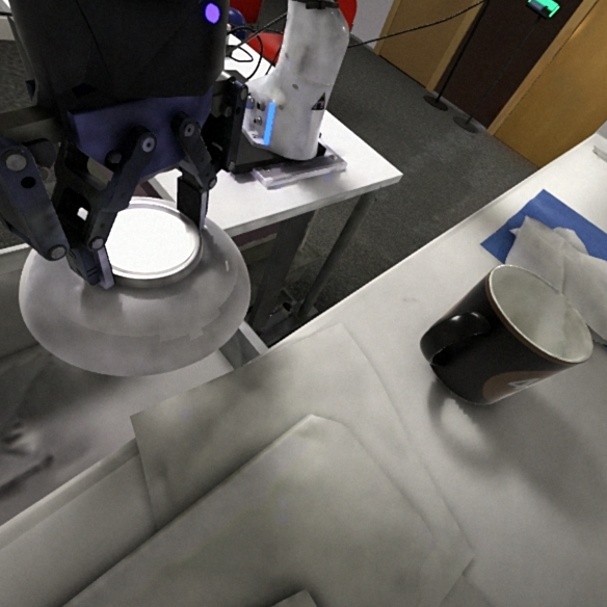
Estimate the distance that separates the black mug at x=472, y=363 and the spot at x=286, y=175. Around 53 centimetres
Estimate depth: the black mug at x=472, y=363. Around 26 centimetres
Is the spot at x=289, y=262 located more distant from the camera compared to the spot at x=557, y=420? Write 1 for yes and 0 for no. 1
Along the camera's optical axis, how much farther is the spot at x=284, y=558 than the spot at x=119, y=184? Around 3 centimetres
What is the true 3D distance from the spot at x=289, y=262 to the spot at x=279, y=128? Around 37 centimetres
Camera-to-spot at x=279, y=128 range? Around 63 centimetres
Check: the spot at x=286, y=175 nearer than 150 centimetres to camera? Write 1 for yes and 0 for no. 1
